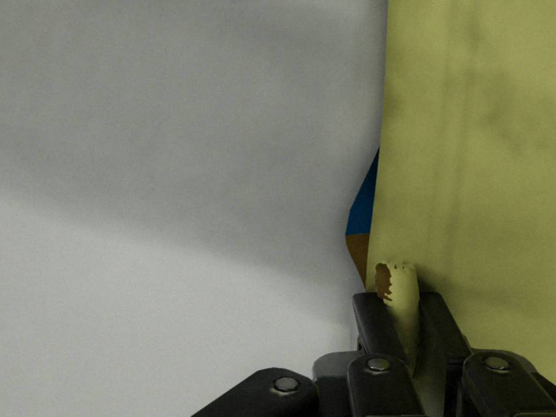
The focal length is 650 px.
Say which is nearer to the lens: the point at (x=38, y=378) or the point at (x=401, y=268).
the point at (x=401, y=268)
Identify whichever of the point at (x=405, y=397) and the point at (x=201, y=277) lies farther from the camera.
the point at (x=201, y=277)
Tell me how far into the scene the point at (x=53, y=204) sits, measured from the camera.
17.2cm
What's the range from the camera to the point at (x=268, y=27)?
15.9cm
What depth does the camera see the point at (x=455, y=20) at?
14.9cm
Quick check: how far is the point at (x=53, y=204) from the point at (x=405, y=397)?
10.7cm
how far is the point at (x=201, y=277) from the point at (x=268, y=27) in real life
6.8cm
